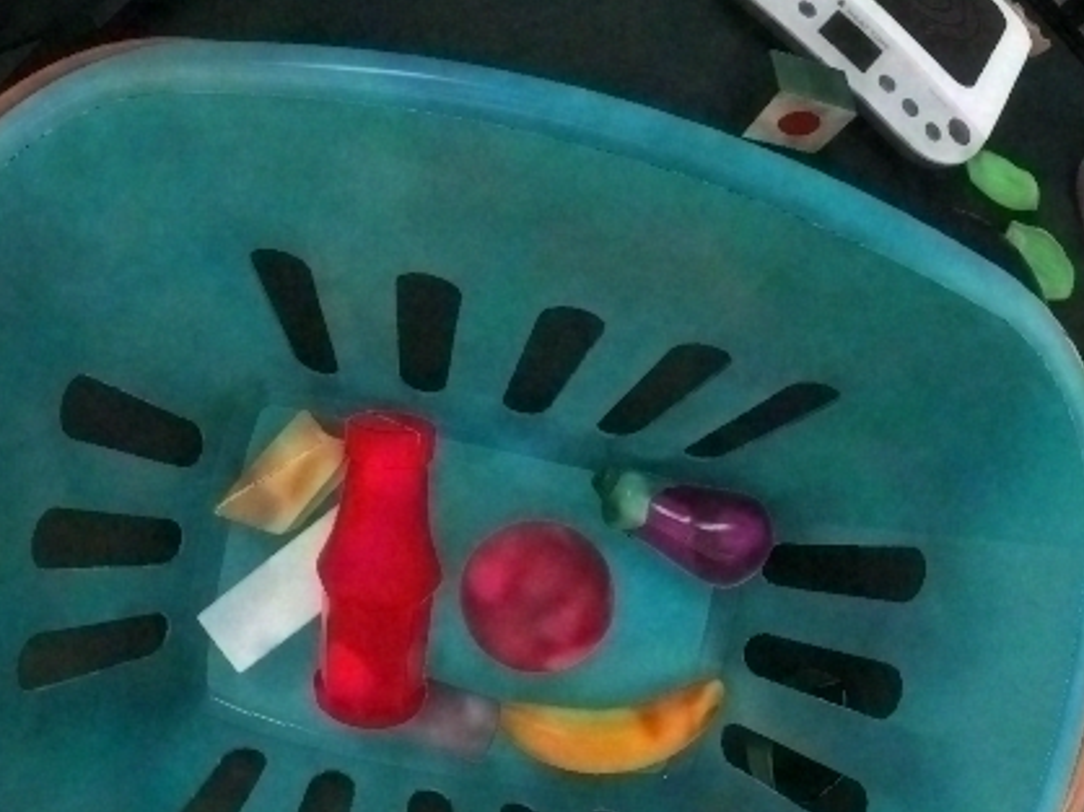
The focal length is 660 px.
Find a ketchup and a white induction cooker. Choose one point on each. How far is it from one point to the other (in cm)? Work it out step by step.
Ketchup: pixel (392, 538), depth ≈ 14.2 cm
White induction cooker: pixel (895, 42), depth ≈ 20.4 cm
Difference in the image plane ≈ 29.7 cm
Depth difference = 20.4 - 14.2 = 6.2 cm
Total distance = √(difference in the image plane² + depth difference²) = √(29.7² + 6.2²) = 30.3 cm
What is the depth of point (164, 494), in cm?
18.0
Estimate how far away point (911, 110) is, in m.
0.209
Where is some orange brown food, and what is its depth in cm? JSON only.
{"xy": [553, 730], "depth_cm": 18.9}
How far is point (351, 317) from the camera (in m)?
0.161
